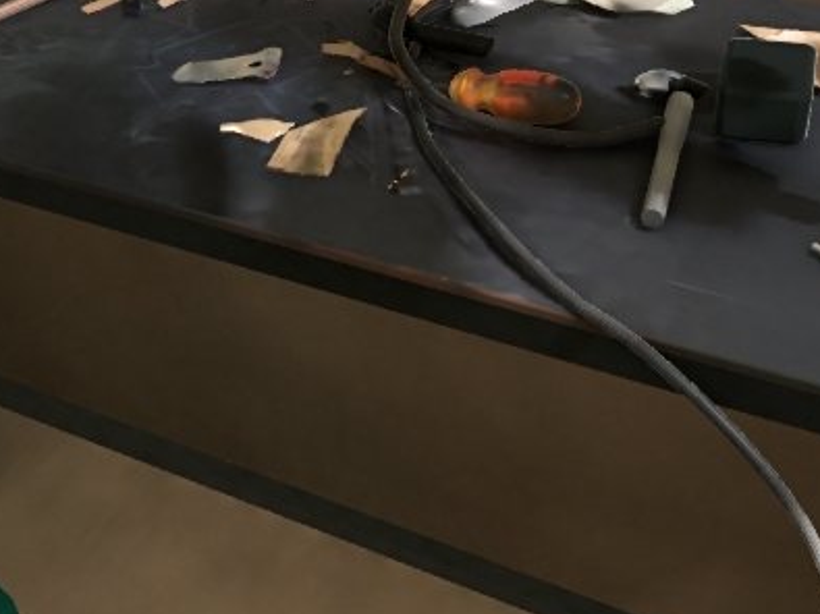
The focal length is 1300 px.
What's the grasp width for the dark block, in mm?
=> Roughly 48 mm.
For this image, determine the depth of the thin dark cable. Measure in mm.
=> The depth is 594 mm.
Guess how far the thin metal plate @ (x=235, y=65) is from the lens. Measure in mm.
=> It's roughly 778 mm from the lens.
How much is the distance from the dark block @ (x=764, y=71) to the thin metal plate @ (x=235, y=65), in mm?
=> approx 304 mm
